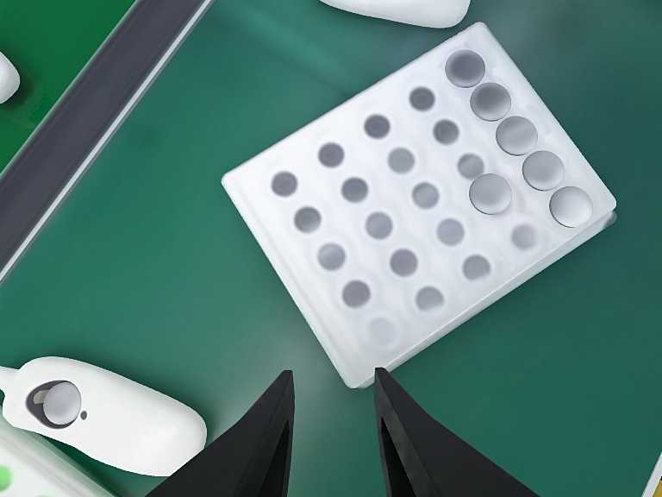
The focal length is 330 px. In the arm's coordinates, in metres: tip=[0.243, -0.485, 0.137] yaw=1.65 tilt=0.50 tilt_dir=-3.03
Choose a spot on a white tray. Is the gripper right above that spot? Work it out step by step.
White tray: pixel (387, 239)
Spot straight below the gripper: (335, 360)
Offset right in the picture ~ 0.025 m
Offset up in the picture ~ 0.055 m
Picture right, in the arm's axes = (cos(yaw), sin(yaw)) = (cos(1.65), sin(1.65)) = (-0.079, 0.997)
Picture up, in the arm's axes = (-sin(yaw), cos(yaw)) = (-0.997, -0.079)
Move = offset right * picture right + offset up * picture up = 0.025 * (-0.079, 0.997) + 0.055 * (-0.997, -0.079) = (-0.057, 0.021) m
Target = tip + move = (0.243, -0.485) + (-0.057, 0.021) = (0.186, -0.464) m
Length of the move = sqrt((-0.057)**2 + 0.021**2) = 0.061 m
Lined up (within 0.02 m)? 0.061 >= 0.02, so no
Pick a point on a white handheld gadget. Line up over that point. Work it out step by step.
White handheld gadget: pixel (142, 428)
Spot straight below the gripper: (335, 360)
Offset right in the picture ~ -0.092 m
Offset up in the picture ~ -0.030 m
Picture right, in the arm's axes = (cos(yaw), sin(yaw)) = (cos(1.65), sin(1.65)) = (-0.079, 0.997)
Picture up, in the arm's axes = (-sin(yaw), cos(yaw)) = (-0.997, -0.079)
Move = offset right * picture right + offset up * picture up = -0.092 * (-0.079, 0.997) + (-0.030) * (-0.997, -0.079) = (0.037, -0.089) m
Target = tip + move = (0.243, -0.485) + (0.037, -0.089) = (0.280, -0.574) m
Length of the move = sqrt(0.037**2 + (-0.089)**2) = 0.096 m
Lined up to begin with (within 0.02 m)? 0.096 >= 0.02, so no
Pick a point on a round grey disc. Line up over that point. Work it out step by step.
Round grey disc: pixel (489, 193)
Spot straight below the gripper: (335, 360)
Offset right in the picture ~ 0.075 m
Offset up in the picture ~ 0.076 m
Picture right, in the arm's axes = (cos(yaw), sin(yaw)) = (cos(1.65), sin(1.65)) = (-0.079, 0.997)
Picture up, in the arm's axes = (-sin(yaw), cos(yaw)) = (-0.997, -0.079)
Move = offset right * picture right + offset up * picture up = 0.075 * (-0.079, 0.997) + 0.076 * (-0.997, -0.079) = (-0.082, 0.069) m
Target = tip + move = (0.243, -0.485) + (-0.082, 0.069) = (0.161, -0.416) m
Length of the move = sqrt((-0.082)**2 + 0.069**2) = 0.107 m
Lined up to begin with (within 0.02 m)? 0.107 >= 0.02, so no
